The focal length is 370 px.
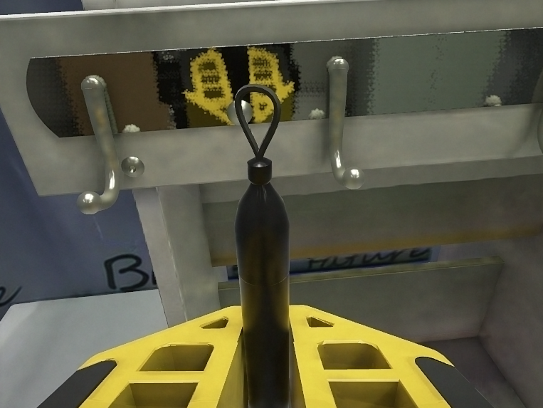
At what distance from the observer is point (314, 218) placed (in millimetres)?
323

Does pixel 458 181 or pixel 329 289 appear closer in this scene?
pixel 458 181

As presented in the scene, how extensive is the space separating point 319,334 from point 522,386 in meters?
0.43

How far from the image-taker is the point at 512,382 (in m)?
0.40

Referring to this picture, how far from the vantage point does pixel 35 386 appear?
427 millimetres

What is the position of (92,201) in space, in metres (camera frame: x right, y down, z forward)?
(-0.052, -0.001, 0.109)

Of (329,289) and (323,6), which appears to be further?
(329,289)

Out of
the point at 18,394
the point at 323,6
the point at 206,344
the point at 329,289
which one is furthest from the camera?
the point at 18,394

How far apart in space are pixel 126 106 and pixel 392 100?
9.3 cm

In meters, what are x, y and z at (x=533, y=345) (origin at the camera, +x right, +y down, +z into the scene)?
(0.256, 0.139, 0.365)

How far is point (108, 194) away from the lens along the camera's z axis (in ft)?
0.41

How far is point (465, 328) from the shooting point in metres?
0.45

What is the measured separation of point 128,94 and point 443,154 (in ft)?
0.39

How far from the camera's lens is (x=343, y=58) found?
12.4 centimetres

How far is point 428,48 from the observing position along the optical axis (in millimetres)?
125

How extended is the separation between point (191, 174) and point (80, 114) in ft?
0.14

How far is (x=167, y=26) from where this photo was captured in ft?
0.38
